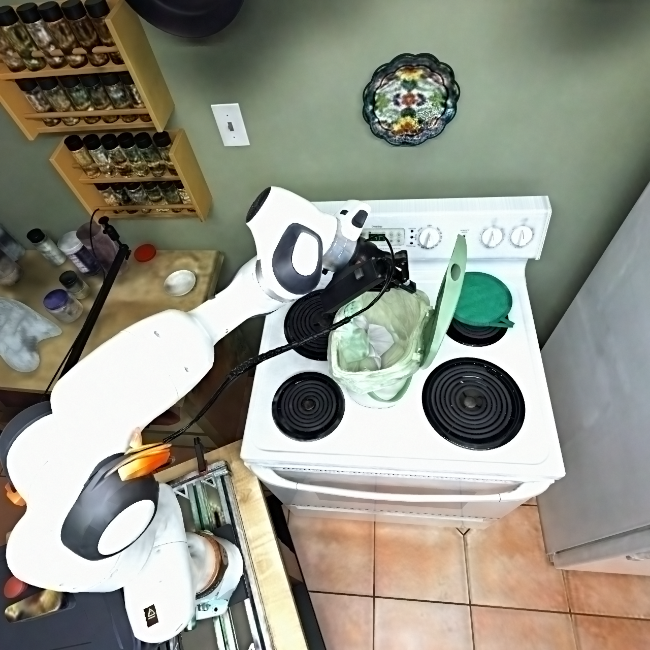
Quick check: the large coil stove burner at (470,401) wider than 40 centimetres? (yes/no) No
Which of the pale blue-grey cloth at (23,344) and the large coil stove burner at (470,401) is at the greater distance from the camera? The pale blue-grey cloth
